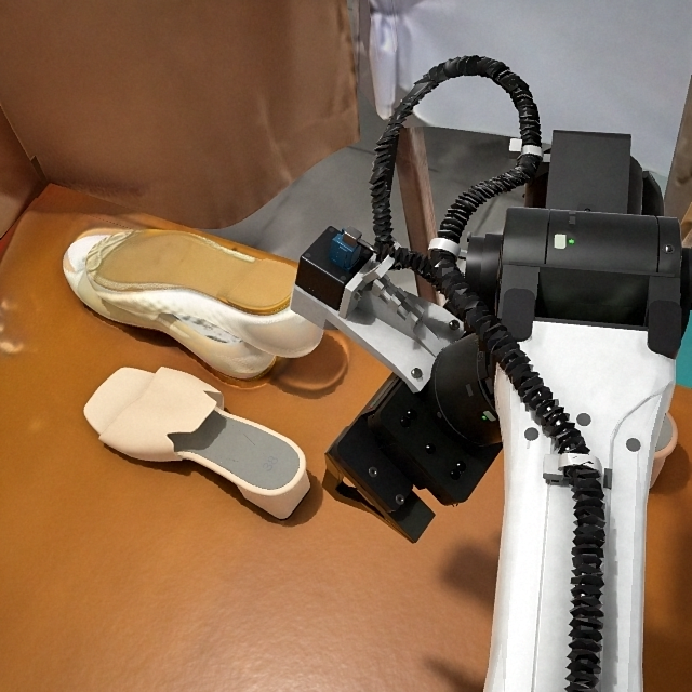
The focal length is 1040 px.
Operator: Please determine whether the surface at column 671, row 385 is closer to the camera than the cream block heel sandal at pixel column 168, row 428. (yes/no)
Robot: Yes.
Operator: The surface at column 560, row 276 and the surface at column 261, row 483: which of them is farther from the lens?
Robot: surface at column 261, row 483
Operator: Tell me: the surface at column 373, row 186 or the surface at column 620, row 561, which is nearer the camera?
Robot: surface at column 620, row 561
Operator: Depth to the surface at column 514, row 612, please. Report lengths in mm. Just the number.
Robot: 329
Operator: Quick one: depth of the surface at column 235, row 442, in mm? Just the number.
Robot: 845
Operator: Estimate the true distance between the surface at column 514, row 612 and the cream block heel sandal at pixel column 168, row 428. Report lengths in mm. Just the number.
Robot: 559
